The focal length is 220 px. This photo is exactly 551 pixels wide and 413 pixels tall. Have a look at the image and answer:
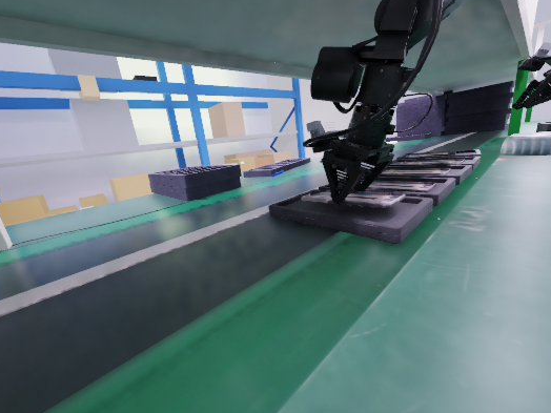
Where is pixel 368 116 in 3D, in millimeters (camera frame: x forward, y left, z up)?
(329, -133, 130)

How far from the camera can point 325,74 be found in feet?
1.104

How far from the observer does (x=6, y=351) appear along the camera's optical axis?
0.186m

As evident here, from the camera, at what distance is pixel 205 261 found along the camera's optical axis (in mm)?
310

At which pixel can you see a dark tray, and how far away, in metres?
[473, 162], 0.666 metres

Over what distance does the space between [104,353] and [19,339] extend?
105 millimetres

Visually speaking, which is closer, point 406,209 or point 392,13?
point 392,13

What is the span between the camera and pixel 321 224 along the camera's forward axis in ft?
1.245

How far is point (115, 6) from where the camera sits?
1.381 feet

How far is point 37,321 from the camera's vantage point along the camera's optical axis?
0.221 metres

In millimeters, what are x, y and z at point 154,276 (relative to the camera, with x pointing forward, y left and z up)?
(283, 160, -93)

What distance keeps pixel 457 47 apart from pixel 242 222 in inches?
50.13

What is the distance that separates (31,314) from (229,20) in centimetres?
66.5

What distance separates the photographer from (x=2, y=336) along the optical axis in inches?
8.00

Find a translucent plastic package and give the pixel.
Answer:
(528, 147)

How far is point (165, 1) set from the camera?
431 mm

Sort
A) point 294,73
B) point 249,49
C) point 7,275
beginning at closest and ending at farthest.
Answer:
point 7,275 → point 249,49 → point 294,73

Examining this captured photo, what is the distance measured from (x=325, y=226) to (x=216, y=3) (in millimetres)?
517

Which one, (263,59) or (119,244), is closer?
(119,244)
